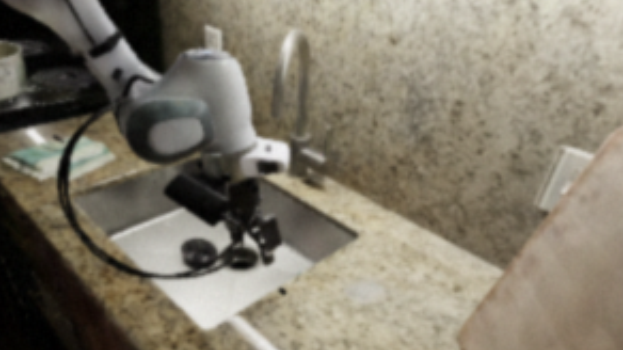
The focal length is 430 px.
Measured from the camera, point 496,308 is 0.60 m away.
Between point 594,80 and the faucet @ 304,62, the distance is 0.53 m.
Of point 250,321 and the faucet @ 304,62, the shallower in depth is point 250,321.
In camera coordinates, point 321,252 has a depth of 1.01 m.
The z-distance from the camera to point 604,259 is 0.46 m.
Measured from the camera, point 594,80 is 0.66 m away.
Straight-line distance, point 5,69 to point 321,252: 0.95 m.
